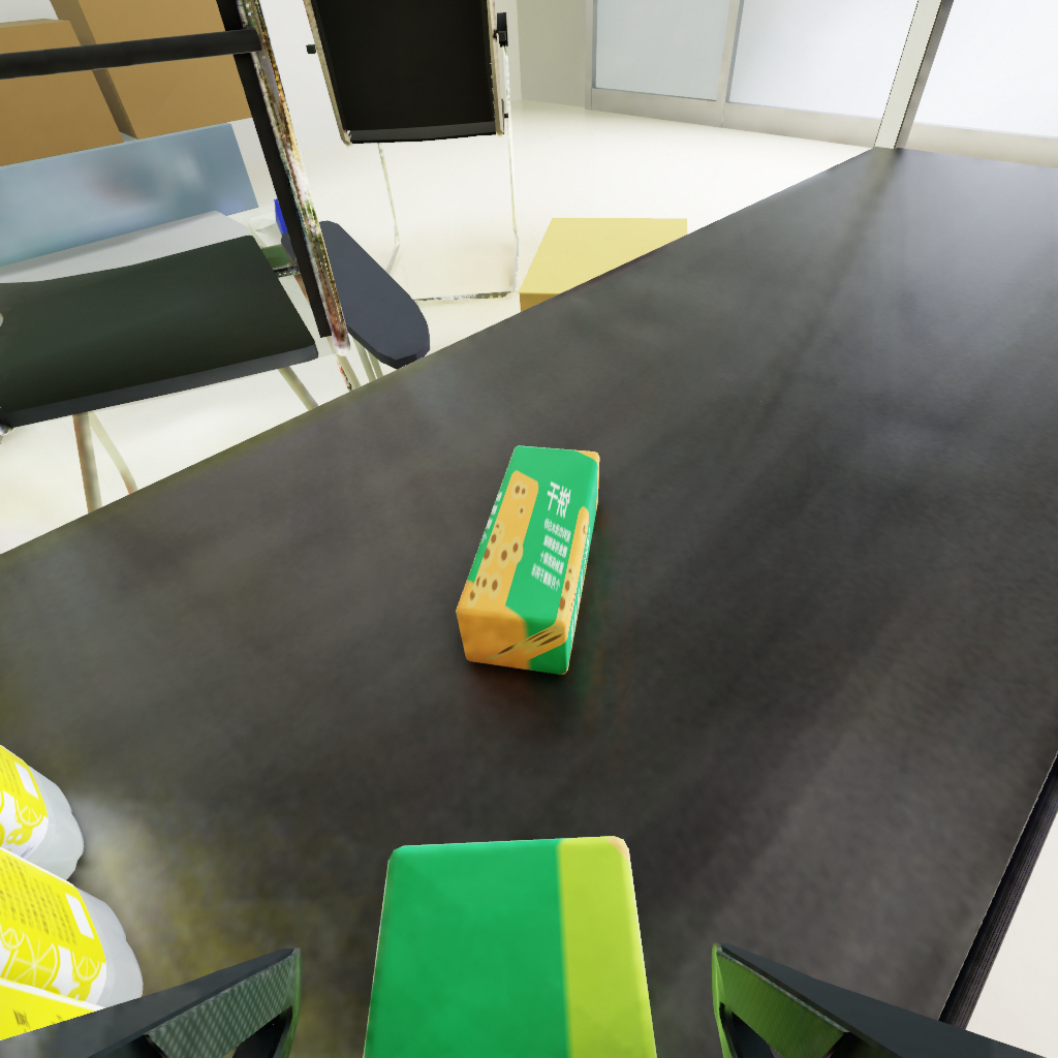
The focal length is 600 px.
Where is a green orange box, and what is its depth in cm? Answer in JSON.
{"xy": [531, 518], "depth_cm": 31.4}
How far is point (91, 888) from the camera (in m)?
0.236
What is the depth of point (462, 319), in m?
1.831
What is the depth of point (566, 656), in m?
0.283
